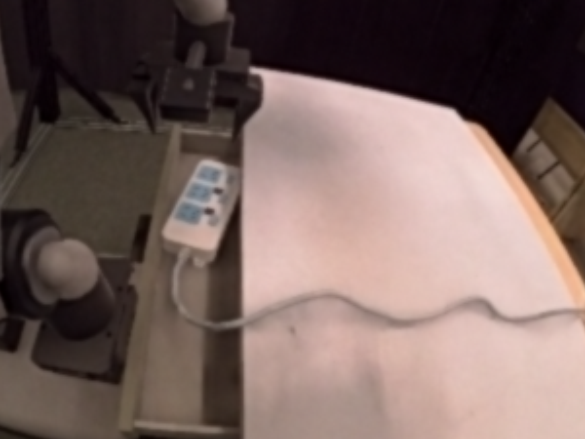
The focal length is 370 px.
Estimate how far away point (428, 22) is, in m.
1.415
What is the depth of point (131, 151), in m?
1.438
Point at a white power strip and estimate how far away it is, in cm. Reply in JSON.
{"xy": [201, 235], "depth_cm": 45.1}
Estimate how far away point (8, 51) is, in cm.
143.2
